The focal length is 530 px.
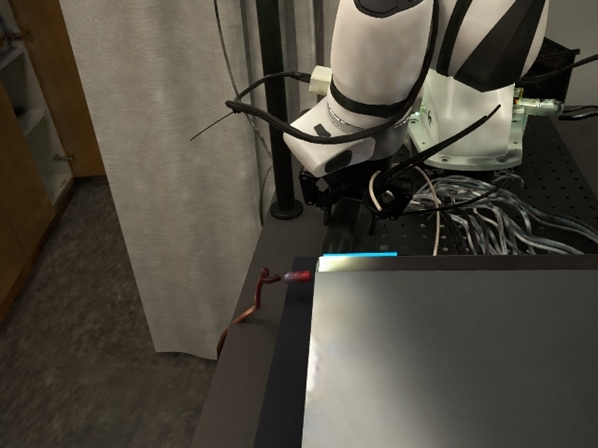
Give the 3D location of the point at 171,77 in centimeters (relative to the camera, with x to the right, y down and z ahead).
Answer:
(-30.3, -34.9, 126.0)

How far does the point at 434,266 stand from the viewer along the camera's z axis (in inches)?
18.59

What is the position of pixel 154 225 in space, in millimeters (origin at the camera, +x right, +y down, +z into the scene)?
(-411, 4, 1513)

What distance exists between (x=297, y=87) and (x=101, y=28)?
490mm

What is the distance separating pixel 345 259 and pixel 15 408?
163.5cm

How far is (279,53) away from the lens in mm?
661

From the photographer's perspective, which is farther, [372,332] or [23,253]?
[23,253]

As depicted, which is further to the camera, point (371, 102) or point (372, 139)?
point (372, 139)

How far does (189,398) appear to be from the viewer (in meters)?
1.69

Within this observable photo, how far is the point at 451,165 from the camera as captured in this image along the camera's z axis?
0.76 metres

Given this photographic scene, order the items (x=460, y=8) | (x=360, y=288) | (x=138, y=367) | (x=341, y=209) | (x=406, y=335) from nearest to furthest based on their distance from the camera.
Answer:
(x=406, y=335) → (x=360, y=288) → (x=460, y=8) → (x=341, y=209) → (x=138, y=367)

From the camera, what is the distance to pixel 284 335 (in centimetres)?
47.4

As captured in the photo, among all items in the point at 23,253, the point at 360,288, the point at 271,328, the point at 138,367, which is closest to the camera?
the point at 360,288

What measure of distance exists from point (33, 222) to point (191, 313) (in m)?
0.96

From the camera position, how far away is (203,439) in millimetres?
499

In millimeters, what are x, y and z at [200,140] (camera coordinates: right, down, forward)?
(-255, -216, 1373)

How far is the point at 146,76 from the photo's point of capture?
4.098ft

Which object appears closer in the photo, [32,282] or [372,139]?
[372,139]

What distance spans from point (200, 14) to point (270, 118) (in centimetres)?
79.4

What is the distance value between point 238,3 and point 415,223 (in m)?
0.71

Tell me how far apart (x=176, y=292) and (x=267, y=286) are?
1042 mm

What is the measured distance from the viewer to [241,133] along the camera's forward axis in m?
1.30

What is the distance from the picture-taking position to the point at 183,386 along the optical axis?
1.72 metres
